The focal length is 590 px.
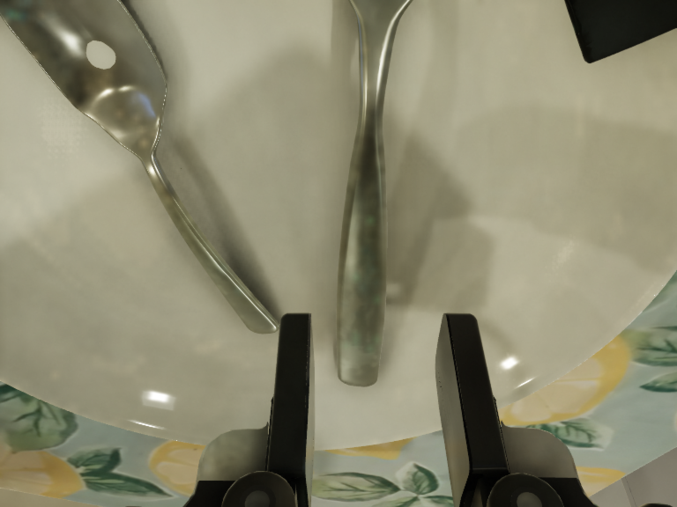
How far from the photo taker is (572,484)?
101 mm

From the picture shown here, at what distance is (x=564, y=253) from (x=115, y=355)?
0.150 meters

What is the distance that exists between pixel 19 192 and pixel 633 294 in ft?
0.569

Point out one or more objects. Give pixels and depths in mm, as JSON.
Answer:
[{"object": "silver utensil", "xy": [120, 104], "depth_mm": 144}, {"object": "silver fork", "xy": [361, 329], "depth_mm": 182}]

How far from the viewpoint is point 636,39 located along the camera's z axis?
9.1cm

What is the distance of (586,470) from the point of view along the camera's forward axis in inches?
11.69

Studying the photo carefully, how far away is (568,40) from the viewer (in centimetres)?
13.1

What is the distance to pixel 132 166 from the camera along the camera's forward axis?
16.1cm

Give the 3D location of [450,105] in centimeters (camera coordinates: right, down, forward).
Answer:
(2.8, -3.7, 14.8)

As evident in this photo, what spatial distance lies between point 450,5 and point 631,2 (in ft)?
0.170

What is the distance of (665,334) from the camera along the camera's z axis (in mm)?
222

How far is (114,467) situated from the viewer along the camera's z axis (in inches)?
11.60

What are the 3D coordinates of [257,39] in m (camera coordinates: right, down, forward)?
(-0.019, -0.050, 0.137)

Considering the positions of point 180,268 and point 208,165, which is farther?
point 180,268

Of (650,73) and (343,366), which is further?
(343,366)

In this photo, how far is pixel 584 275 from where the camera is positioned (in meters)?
0.172
